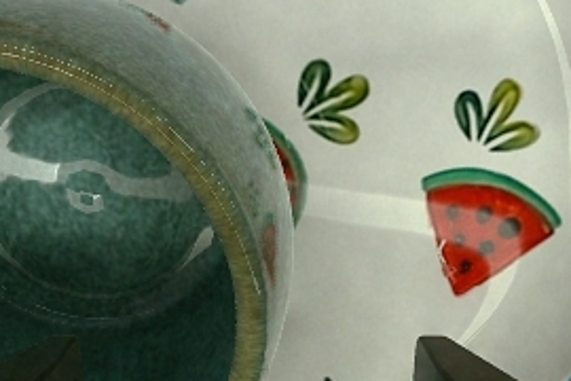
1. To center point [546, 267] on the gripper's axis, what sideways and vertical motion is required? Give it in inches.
right 3.0 and down 0.9
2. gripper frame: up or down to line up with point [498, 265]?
down
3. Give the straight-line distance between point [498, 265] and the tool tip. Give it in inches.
4.4
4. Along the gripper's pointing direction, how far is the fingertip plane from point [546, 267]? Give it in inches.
3.4
